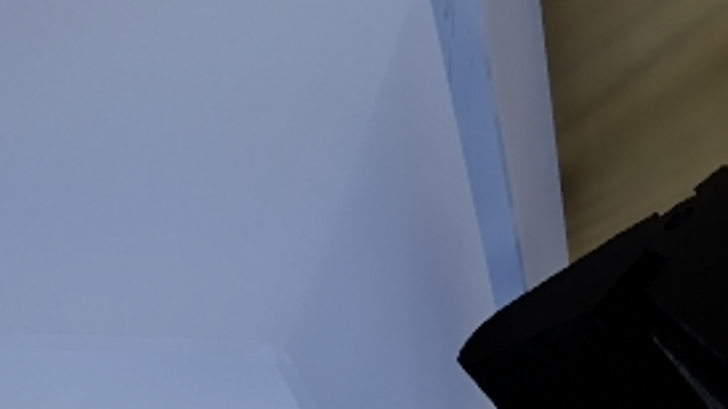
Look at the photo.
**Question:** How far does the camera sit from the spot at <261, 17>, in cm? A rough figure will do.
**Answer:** 9

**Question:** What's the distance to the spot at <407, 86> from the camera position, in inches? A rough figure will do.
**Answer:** 3

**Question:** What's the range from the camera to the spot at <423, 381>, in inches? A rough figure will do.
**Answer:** 4

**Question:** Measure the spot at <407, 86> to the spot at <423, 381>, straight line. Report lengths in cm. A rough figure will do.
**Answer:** 3

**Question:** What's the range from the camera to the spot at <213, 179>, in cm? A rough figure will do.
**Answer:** 7

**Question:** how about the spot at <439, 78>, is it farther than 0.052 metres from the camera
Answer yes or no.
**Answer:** yes

